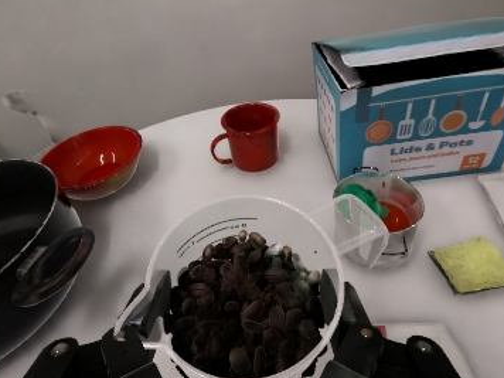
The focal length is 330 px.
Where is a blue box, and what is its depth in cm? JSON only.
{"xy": [465, 71], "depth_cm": 37.6}
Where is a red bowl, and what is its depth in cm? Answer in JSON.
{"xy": [87, 172], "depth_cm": 57.5}
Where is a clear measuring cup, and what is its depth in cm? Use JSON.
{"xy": [333, 222], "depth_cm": 15.5}
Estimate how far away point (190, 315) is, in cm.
16.2
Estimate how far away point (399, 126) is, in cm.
41.2
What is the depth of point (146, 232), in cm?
45.3
